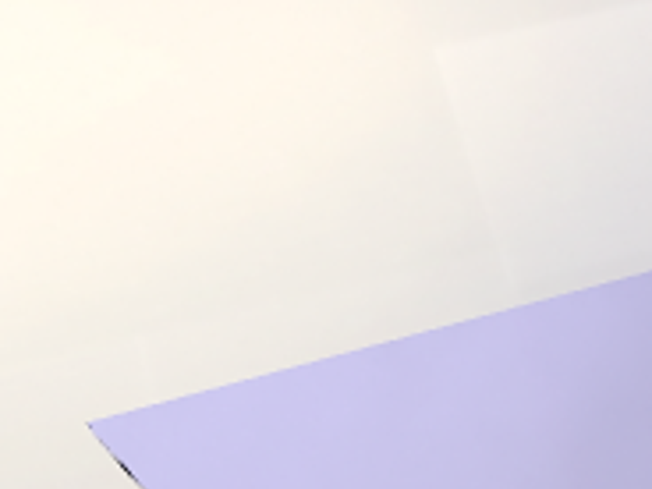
Checking: how far is the surface at (x=451, y=451) from the lavender sheet at (x=604, y=451)? Round it. Say it as you would aloud.

two centimetres

Estimate, in the real 3D scene, the distance from the surface at (x=543, y=377) to the surface at (x=132, y=437). Round it. Say it as you would aloud.

six centimetres

Depth reading at the surface at (x=132, y=437)? Round it. Say it as you would aloud.

twenty centimetres

Estimate how far from the lens the lavender sheet at (x=604, y=451) is. Round it. Say it as you would aloud.

nineteen centimetres

Estimate how far from the lens the surface at (x=543, y=377) is. Round it. Say it as you would aloud.

twenty centimetres

Quick one: depth of the surface at (x=572, y=462)? Round it. Say it as you would aloud.

nineteen centimetres

